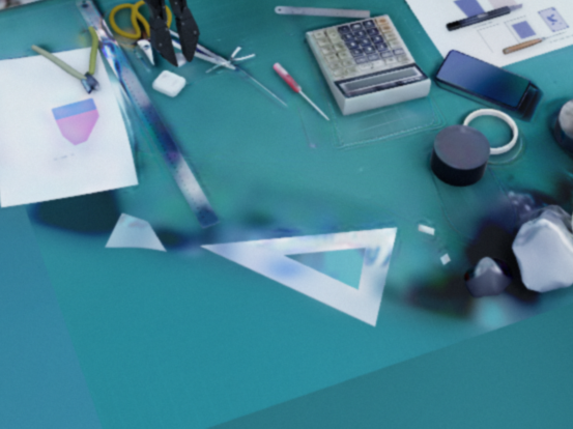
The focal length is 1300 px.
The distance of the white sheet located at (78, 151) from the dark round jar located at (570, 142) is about 3 ft.
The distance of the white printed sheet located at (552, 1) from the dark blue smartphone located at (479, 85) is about 1 ft.
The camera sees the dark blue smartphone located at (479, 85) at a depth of 7 ft.
